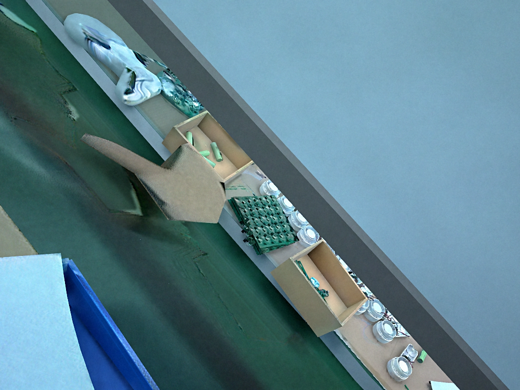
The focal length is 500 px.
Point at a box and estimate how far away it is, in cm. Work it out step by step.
Position in the image: (328, 321)
Edges: (295, 254), (346, 322)
Span in pixels = √((346 - 295)² + (322 - 254)²) = 85 px
True span ≈ 16.7 cm
Distance from the camera = focal length × true span / span in pixels = 500 × 16.7 / 85 = 98.2 cm
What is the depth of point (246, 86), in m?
0.47
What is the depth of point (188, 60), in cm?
47.6
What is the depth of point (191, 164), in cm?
102.9
